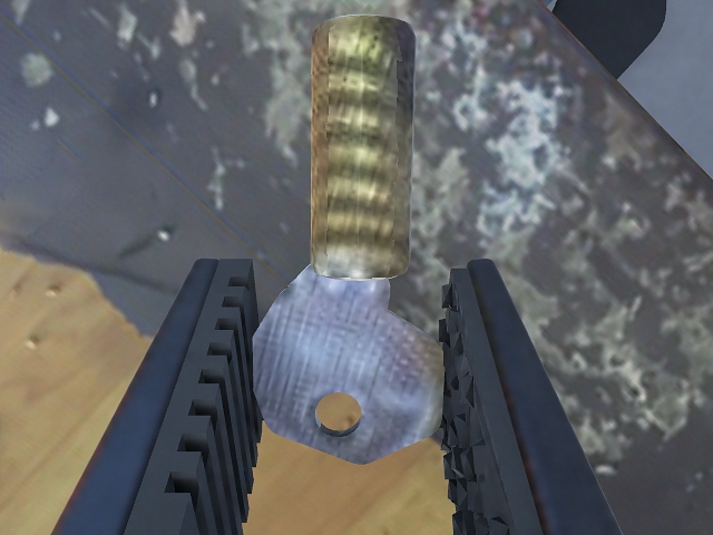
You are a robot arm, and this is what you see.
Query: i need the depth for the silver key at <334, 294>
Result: 75 mm
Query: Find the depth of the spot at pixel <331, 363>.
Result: 76 mm
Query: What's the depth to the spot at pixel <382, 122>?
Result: 67 mm
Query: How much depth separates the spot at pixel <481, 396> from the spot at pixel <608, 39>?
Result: 929 mm
